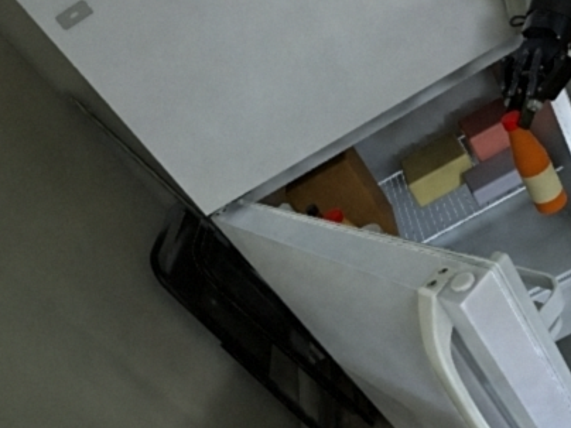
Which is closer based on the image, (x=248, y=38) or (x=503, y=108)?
(x=248, y=38)

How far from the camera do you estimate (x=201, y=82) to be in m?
1.019

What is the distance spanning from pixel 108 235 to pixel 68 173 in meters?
0.193

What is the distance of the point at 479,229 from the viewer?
5.819 ft

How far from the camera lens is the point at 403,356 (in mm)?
825

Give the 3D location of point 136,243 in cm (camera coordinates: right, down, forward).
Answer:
(-39.7, 9.2, 176.5)

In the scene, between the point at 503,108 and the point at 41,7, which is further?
the point at 503,108

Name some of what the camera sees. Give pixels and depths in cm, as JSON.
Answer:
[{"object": "folded chair", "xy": [249, 339], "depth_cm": 181.3}, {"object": "yellow box", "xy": [451, 158], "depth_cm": 146.3}, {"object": "refrigerator door", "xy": [485, 406], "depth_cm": 69.2}, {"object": "sauce bottle", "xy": [540, 192], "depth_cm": 77.4}]

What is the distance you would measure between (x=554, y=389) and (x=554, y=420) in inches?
1.61

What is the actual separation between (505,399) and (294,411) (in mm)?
1346

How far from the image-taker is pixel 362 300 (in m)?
0.772

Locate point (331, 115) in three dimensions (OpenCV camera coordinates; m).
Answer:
(0.093, -0.173, 1.029)

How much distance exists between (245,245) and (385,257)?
472 millimetres

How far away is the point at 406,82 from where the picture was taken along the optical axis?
0.993m

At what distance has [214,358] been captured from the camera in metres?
1.744

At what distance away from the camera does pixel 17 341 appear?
1.193 metres

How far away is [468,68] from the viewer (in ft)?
3.429
